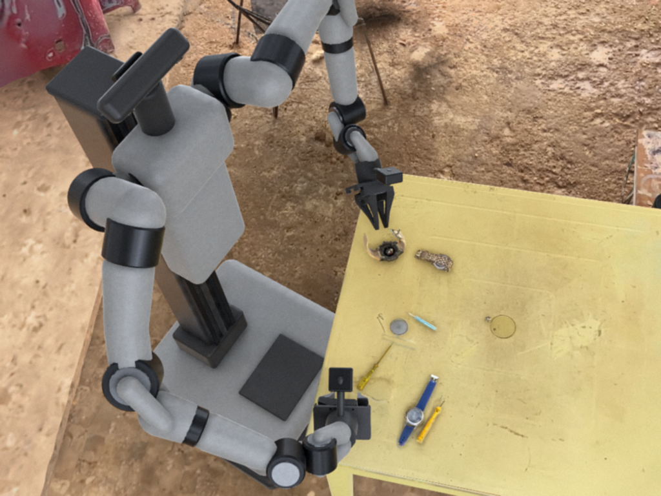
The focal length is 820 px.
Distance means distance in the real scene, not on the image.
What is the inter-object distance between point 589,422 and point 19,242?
187.1 centimetres

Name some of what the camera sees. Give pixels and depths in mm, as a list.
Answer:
- brown watch [445,262]: 1709 mm
- blue strap watch [417,415]: 1548 mm

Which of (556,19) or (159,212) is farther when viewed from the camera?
(556,19)

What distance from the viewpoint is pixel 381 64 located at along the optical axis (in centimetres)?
294.5

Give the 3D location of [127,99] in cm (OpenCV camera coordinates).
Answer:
(-29.8, -21.7, 119.9)

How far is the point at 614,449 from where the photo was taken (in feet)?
4.912

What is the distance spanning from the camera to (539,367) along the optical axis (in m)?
1.589

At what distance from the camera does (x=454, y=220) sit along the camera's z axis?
1776 mm

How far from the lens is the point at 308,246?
8.440 ft

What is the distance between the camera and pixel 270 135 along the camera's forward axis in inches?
110.59

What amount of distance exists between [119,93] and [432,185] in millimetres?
835

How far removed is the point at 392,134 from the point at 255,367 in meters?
1.017

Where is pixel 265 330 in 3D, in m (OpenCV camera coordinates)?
(-0.177, 0.225, 2.230)

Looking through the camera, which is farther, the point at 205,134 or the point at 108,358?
the point at 205,134

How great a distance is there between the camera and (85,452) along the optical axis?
228.4 centimetres

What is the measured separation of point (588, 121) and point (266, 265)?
118.5 centimetres

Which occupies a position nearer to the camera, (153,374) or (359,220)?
(153,374)

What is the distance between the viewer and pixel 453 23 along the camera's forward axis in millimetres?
3022
